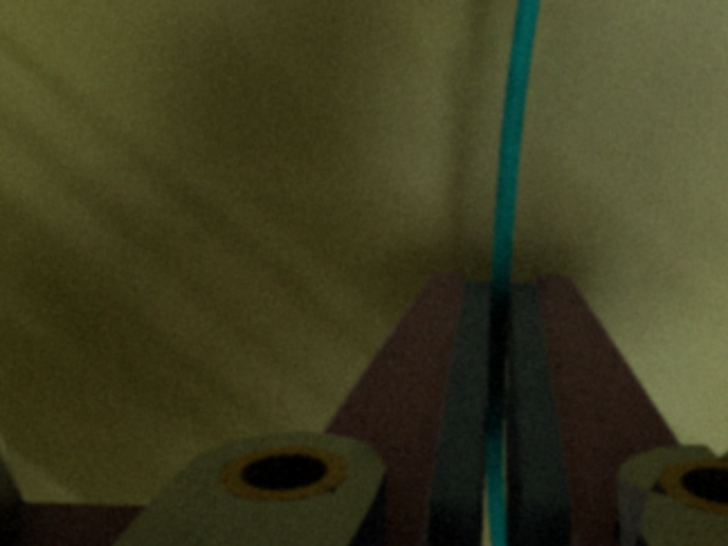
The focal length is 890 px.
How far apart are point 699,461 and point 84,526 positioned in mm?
32

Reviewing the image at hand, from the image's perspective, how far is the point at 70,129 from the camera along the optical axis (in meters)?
0.149

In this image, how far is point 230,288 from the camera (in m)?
0.151

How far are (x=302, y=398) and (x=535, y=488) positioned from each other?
0.340 ft

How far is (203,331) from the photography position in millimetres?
153

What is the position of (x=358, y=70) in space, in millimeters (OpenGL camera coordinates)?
(0, 29, -140)

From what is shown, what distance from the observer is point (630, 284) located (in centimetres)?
14.0

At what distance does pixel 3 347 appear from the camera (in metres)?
0.159

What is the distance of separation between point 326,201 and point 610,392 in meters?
0.085

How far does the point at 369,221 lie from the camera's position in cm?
14.5

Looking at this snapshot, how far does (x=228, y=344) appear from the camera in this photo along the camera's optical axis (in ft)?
0.502

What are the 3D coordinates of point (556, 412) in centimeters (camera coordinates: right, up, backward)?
(1.4, -1.0, -6.5)

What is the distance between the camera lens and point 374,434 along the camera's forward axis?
0.059 metres

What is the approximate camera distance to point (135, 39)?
14.5 centimetres

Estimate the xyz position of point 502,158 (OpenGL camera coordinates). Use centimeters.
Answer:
(1.6, 1.2, -10.2)
